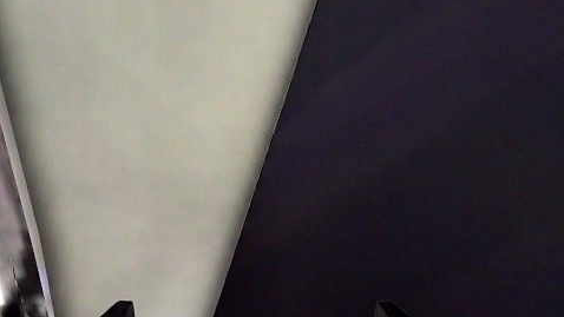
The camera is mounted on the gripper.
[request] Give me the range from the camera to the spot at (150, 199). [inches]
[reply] 6.1 in
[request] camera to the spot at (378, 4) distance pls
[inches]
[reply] 5.4 in
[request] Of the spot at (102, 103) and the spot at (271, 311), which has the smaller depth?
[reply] the spot at (102, 103)
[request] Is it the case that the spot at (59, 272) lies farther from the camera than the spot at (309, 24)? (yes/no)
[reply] yes
